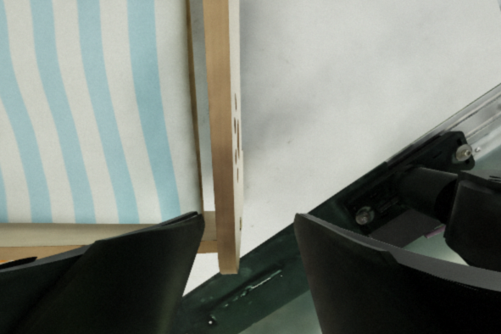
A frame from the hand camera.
<question>How far ahead of your fingertips is pixel (x=91, y=210), counting only the way the gripper faces?</question>
<answer>24mm</answer>
<question>How far is it from the fingertips to pixel (x=460, y=9)?</question>
<answer>389mm</answer>
<question>Before grasping pixel (x=91, y=210), does the gripper need to go left?</question>
<answer>yes</answer>
